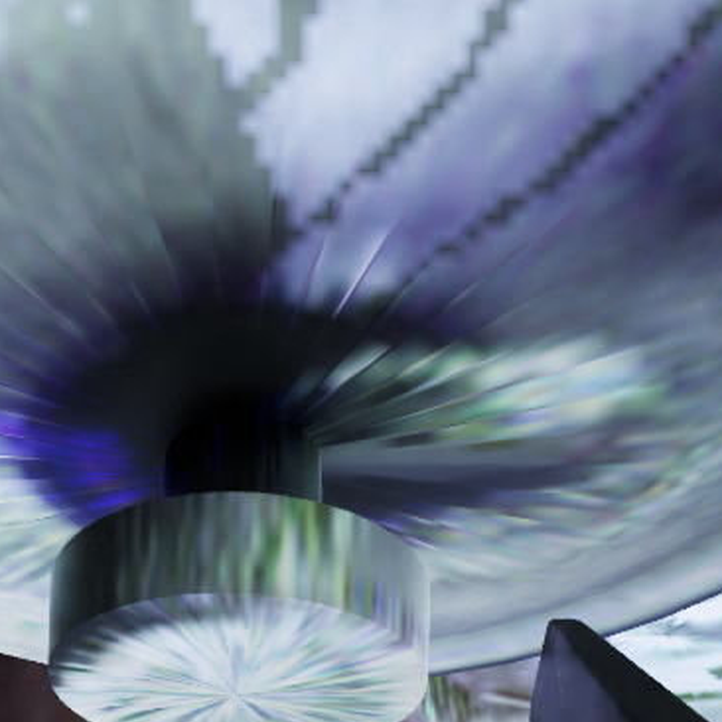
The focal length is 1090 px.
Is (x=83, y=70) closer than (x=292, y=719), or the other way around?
(x=83, y=70)

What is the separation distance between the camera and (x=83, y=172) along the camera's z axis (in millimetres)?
97

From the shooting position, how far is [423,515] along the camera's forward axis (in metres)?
0.138

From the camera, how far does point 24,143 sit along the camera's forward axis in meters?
0.095

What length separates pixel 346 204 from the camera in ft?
0.332

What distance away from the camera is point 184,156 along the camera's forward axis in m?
0.097

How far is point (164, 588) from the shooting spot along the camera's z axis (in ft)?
0.306

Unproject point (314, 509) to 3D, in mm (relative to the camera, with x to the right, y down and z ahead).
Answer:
(-4, 14, 99)

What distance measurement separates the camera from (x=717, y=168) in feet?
0.346

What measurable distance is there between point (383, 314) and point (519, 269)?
1.3 centimetres

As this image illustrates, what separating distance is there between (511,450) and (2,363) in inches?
2.30

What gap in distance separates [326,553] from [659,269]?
4.3cm

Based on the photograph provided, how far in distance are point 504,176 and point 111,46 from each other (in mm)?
36

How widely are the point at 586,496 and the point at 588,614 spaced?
5.3 cm

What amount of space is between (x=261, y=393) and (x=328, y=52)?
0.126ft

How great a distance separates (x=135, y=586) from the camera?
9.4 cm

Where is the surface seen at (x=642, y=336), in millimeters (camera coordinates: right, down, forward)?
(28, -2, 118)

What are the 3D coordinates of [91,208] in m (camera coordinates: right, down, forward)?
(-0.025, -0.014, 0.100)

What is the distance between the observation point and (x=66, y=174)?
3.83 inches
